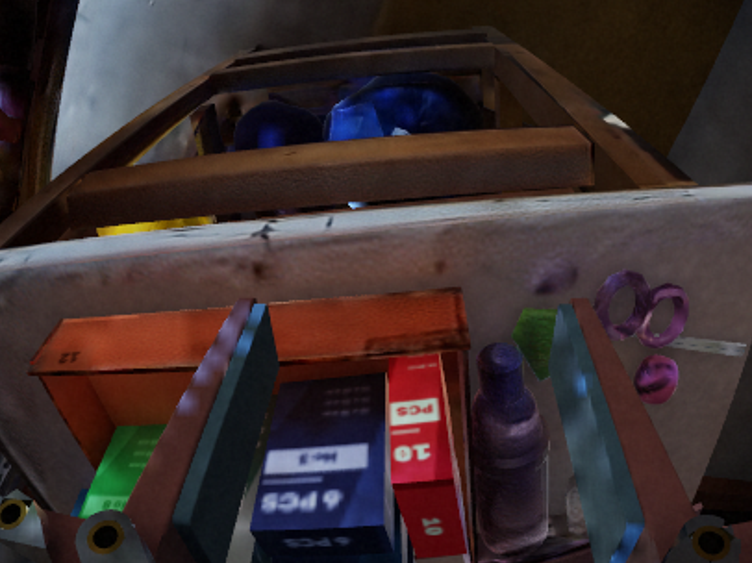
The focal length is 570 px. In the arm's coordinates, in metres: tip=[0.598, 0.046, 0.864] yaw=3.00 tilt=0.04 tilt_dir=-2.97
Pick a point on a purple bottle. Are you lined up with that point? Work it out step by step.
Purple bottle: pixel (519, 458)
Going straight down, the gripper lands at: (400, 12)
Error right in the picture ≈ 0.052 m
Error up in the picture ≈ -0.137 m
Picture right, in the arm's axes = (cos(yaw), sin(yaw)) = (cos(3.00), sin(3.00)) = (-0.990, 0.141)
Picture up, in the arm's axes = (-sin(yaw), cos(yaw)) = (-0.141, -0.990)
Move = error right × picture right + error up × picture up = 0.052 × (-0.990, 0.141) + (-0.137) × (-0.141, -0.990) = (-0.032, 0.143) m
New position = tip + move = (0.598, 0.046) + (-0.032, 0.143) = (0.566, 0.189) m
Length of the move = √((-0.032)² + 0.143²) = 0.147 m
Lined up (within 0.02 m)? 0.147 ≥ 0.02, so no
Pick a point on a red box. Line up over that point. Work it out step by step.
Red box: pixel (423, 463)
Going straight down, the gripper lands at: (400, 12)
Error right in the picture ≈ 0.003 m
Error up in the picture ≈ -0.074 m
Picture right, in the arm's axes = (cos(yaw), sin(yaw)) = (cos(3.00), sin(3.00)) = (-0.990, 0.141)
Picture up, in the arm's axes = (-sin(yaw), cos(yaw)) = (-0.141, -0.990)
Move = error right × picture right + error up × picture up = 0.003 × (-0.990, 0.141) + (-0.074) × (-0.141, -0.990) = (0.007, 0.074) m
New position = tip + move = (0.598, 0.046) + (0.007, 0.074) = (0.605, 0.120) m
Length of the move = √(0.007² + 0.074²) = 0.074 m
Lined up to begin with (within 0.02 m)? 0.074 ≥ 0.02, so no
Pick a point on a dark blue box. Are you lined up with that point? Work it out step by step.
Dark blue box: pixel (330, 432)
Going straight down, the gripper lands at: (400, 12)
Error right in the picture ≈ -0.037 m
Error up in the picture ≈ -0.104 m
Picture right, in the arm's axes = (cos(yaw), sin(yaw)) = (cos(3.00), sin(3.00)) = (-0.990, 0.141)
Picture up, in the arm's axes = (-sin(yaw), cos(yaw)) = (-0.141, -0.990)
Move = error right × picture right + error up × picture up = -0.037 × (-0.990, 0.141) + (-0.104) × (-0.141, -0.990) = (0.051, 0.098) m
New position = tip + move = (0.598, 0.046) + (0.051, 0.098) = (0.649, 0.144) m
Length of the move = √(0.051² + 0.098²) = 0.110 m
Lined up (within 0.02 m)? 0.110 ≥ 0.02, so no
